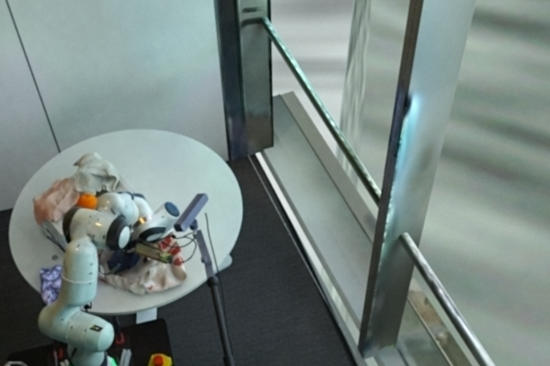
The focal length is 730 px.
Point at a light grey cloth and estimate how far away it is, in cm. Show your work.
Pixel: (96, 169)
Edge pixels: (74, 175), (118, 172)
Size in pixels = √((118 - 74)² + (175 - 172)²) = 44 px
True size ≈ 18.0 cm
Distance from the camera = focal length × true size / size in pixels = 730 × 18.0 / 44 = 298.6 cm
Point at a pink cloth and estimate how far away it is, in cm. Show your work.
Pixel: (63, 198)
Edge pixels: (34, 218), (73, 185)
Size in pixels = √((73 - 34)² + (218 - 185)²) = 51 px
True size ≈ 22.0 cm
Distance from the camera = focal length × true size / size in pixels = 730 × 22.0 / 51 = 314.9 cm
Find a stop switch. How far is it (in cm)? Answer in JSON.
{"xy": [159, 362], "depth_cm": 253.0}
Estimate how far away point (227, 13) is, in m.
3.469
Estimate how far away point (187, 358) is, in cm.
344.7
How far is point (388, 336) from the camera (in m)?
3.241
